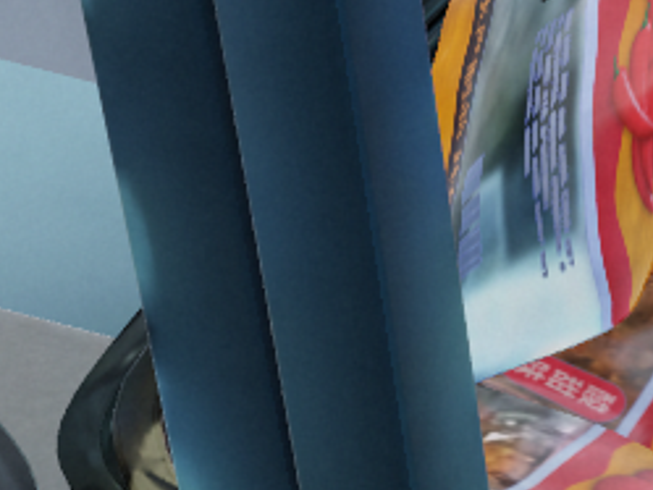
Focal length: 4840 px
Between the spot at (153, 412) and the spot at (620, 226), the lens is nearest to the spot at (620, 226).
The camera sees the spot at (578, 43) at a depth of 108.8 cm.
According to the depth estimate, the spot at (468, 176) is 113.0 cm from the camera.
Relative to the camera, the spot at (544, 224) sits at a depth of 108.7 cm.
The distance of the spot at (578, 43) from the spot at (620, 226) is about 5.2 cm.
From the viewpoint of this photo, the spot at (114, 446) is 155.3 cm away.
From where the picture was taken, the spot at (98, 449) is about 154.7 cm away.
